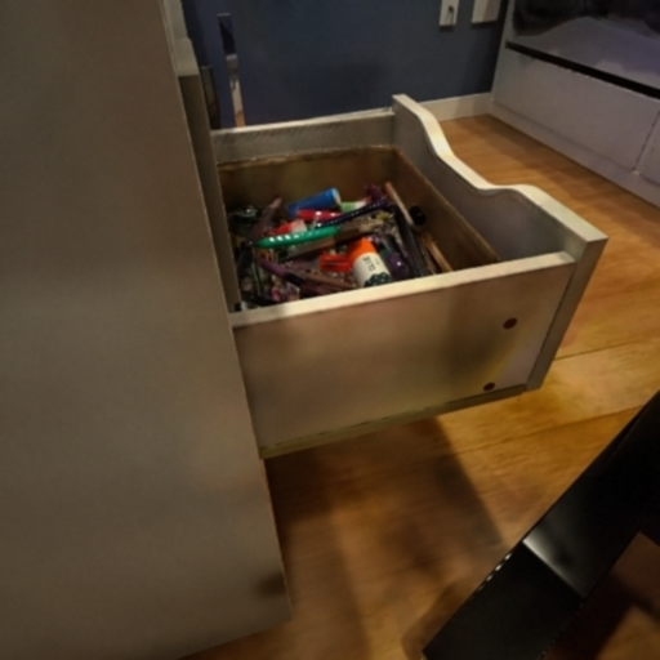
<question>From this vantage point, how far off is the mauve pen @ [282, 272] (centimetres)? Round it.</question>
<answer>About 35 centimeters from the camera.</answer>
<question>Tell me how far into the scene the navy pen @ [365, 210] sits, measured from the camera. Answer in centimetres. Round it.</question>
<answer>It's 41 centimeters away.</answer>
<question>In this picture, how far from the camera is the blue glue stick @ [321, 201] (centimetres)? Round it.</question>
<answer>Somewhere near 42 centimeters.</answer>
